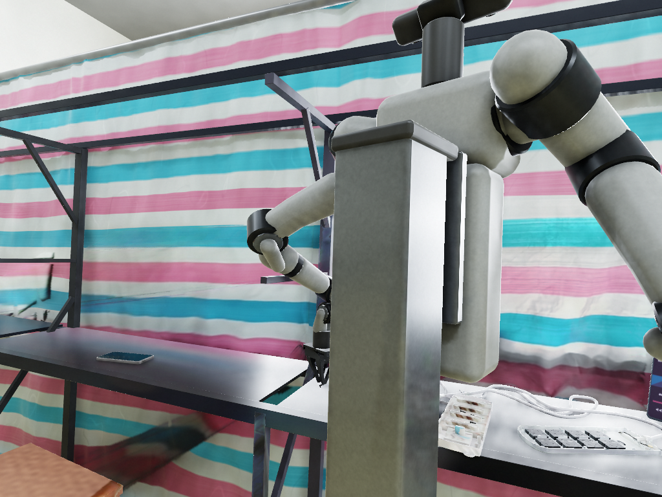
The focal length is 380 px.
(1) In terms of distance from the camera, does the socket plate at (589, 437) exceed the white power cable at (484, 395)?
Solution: no
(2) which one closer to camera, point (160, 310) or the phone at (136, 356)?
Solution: the phone at (136, 356)
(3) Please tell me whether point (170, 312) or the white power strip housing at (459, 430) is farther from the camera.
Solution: point (170, 312)
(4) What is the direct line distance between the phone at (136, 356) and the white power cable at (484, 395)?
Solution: approx. 105.2 cm
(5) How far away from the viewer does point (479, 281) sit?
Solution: approx. 48.7 cm
